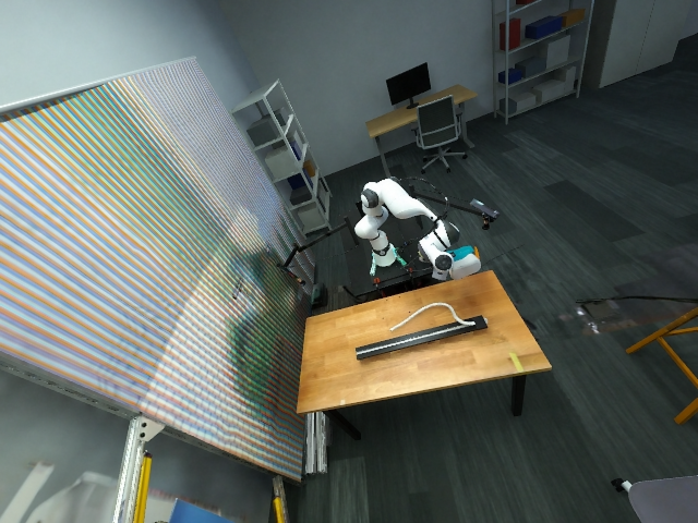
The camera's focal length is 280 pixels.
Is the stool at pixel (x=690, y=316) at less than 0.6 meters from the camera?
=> no
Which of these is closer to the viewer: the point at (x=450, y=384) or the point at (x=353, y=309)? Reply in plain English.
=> the point at (x=450, y=384)
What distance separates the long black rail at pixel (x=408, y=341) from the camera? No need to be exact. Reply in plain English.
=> Estimated at 1.4 meters.
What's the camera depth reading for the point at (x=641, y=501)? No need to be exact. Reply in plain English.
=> 1.0 meters from the camera.
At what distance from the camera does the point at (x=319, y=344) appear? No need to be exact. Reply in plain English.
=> Roughly 1.7 meters.
